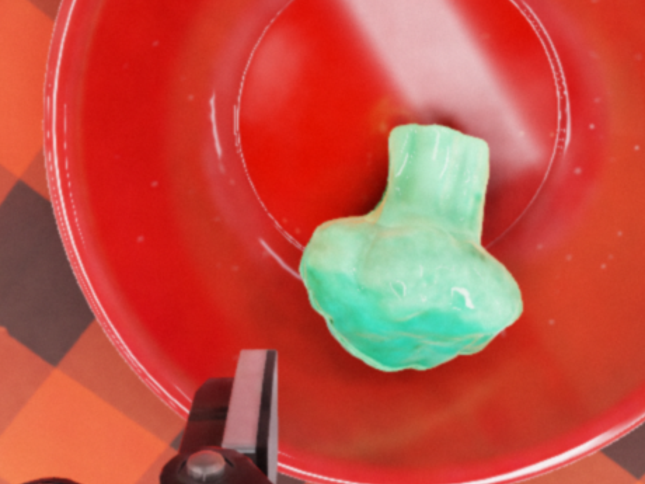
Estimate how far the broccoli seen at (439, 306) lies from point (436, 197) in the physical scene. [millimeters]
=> 30mm
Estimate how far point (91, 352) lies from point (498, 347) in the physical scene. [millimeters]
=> 118mm
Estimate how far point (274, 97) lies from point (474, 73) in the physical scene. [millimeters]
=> 54mm
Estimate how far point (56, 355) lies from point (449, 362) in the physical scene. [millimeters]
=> 114mm
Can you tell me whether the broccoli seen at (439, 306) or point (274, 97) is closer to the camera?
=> the broccoli seen at (439, 306)
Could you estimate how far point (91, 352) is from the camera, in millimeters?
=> 260mm
